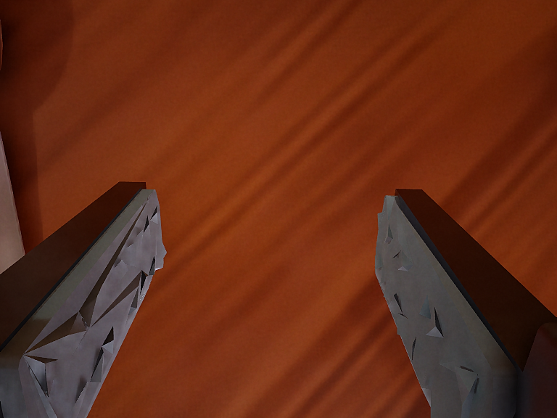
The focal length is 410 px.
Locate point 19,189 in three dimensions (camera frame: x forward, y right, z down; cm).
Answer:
(13.1, -8.2, -0.6)

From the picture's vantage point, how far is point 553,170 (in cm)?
15.7

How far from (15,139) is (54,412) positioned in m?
0.12

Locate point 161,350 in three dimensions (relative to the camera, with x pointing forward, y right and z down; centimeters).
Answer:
(13.5, -3.9, 4.7)

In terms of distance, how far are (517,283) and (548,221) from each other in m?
0.14

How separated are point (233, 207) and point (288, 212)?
1.9cm

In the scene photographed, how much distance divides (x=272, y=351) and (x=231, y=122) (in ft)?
0.26

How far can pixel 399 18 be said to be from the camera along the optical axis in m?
0.15

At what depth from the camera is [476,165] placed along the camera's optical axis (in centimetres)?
15.2

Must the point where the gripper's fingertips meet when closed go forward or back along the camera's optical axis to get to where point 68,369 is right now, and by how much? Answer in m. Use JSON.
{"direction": "back", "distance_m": 0.031}

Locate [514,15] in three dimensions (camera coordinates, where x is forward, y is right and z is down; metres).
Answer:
(0.156, 0.090, -0.074)

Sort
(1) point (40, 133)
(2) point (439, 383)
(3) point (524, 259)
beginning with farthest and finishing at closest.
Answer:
(3) point (524, 259)
(1) point (40, 133)
(2) point (439, 383)

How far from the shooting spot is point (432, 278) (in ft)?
0.15

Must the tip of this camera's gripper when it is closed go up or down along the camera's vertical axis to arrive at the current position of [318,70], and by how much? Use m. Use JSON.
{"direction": "up", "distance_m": 0.053}

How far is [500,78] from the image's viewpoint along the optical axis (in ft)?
0.51

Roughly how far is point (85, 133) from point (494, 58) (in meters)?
0.15

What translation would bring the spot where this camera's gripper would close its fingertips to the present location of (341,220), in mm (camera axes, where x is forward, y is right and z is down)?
(74, 24, 0)

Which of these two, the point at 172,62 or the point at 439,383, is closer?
the point at 439,383

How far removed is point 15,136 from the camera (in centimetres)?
13.1

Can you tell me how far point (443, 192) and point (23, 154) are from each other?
144mm

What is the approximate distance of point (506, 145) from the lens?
0.506 ft

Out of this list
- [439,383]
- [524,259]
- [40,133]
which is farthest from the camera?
[524,259]

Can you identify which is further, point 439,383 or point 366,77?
point 366,77

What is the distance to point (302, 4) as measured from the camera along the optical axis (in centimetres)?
14.5

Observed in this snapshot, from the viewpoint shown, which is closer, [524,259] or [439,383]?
[439,383]

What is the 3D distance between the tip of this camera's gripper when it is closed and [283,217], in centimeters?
7.1

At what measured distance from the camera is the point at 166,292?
0.446ft
